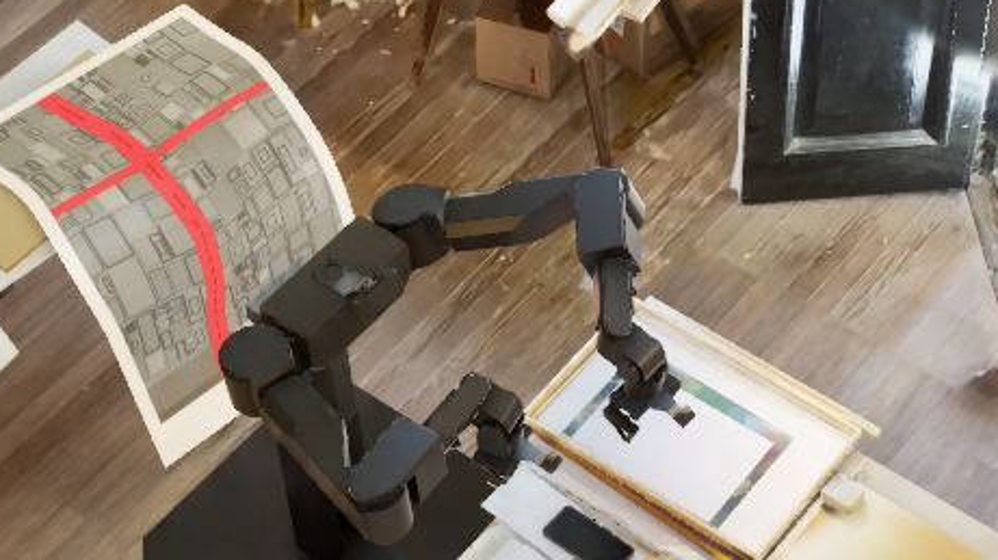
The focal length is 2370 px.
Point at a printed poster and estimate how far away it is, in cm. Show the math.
Pixel: (146, 130)
Opposite edges: (80, 289), (318, 131)
Apparent size = √((318 − 80)² + (289 − 131)²) = 286 px
Physical size ≈ 60.4 cm
Distance = focal length × physical size ÷ apparent size = 2370 × 60.4 ÷ 286 = 500.5 cm
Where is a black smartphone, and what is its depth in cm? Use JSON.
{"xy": [563, 535], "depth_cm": 395.8}
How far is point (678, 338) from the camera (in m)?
4.216
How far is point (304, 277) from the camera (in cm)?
401.7
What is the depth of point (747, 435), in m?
4.066
